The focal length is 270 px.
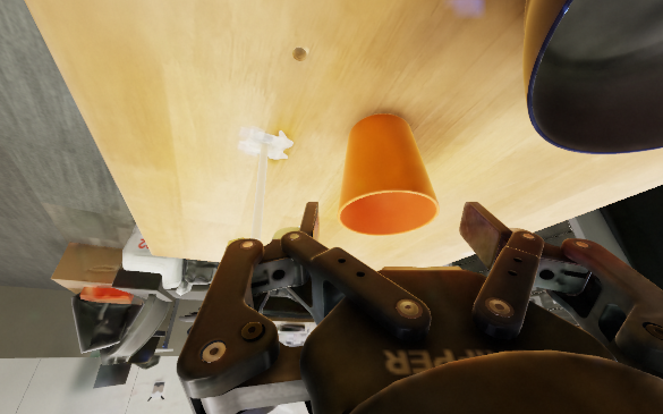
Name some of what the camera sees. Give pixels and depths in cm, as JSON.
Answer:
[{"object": "orange cup", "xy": [375, 162], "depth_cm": 18.9}]

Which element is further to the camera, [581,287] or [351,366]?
[581,287]

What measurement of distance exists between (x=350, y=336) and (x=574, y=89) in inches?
8.46

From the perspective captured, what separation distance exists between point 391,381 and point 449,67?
0.651 feet

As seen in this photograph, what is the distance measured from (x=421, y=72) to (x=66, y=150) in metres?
1.890

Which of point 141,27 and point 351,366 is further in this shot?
point 141,27

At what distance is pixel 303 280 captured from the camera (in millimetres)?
119

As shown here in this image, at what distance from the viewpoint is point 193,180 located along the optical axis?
1.037 feet

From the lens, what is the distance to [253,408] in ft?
0.241

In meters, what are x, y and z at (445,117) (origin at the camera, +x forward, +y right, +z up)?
(0.226, 0.098, 0.076)

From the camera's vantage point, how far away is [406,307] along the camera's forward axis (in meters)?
0.073

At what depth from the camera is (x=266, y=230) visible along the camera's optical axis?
0.442 metres

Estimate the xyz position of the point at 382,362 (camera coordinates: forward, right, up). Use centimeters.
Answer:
(6.6, 1.3, -3.8)

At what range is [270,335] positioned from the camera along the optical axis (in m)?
0.071

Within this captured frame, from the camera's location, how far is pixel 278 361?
0.074 m

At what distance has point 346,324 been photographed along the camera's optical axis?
0.076 m

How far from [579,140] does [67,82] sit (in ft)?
1.159
